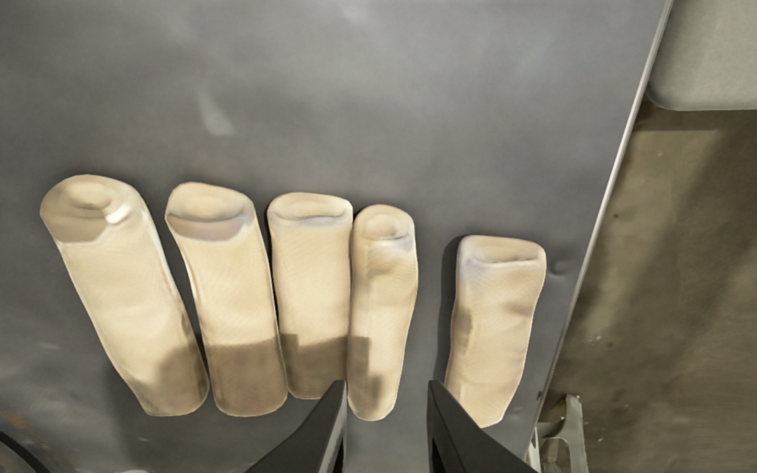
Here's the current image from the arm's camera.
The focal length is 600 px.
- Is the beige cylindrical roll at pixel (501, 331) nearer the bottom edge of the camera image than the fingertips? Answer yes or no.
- No.
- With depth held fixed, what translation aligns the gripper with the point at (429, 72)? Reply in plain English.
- Needs 1.2 cm to the right and 7.5 cm up to point at the point at (429, 72).
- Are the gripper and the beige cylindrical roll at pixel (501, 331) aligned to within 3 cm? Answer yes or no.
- No
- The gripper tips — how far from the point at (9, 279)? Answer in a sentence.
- It's 15.9 cm.
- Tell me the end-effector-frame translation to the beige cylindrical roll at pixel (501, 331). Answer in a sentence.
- The fingertips will meet the beige cylindrical roll at pixel (501, 331) after a gripper-frame move of 4.2 cm to the right, 1.8 cm down and 5.7 cm forward.
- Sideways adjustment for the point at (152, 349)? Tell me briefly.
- Best guess: 8.3 cm to the left.
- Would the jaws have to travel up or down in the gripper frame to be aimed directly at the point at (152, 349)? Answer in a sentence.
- In gripper coordinates, the vertical direction toward the point at (152, 349) is down.
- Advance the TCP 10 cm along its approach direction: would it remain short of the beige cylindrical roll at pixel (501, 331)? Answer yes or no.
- No
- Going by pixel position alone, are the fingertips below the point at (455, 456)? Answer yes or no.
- No.
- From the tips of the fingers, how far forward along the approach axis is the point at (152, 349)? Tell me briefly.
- About 5.3 cm, forward only.
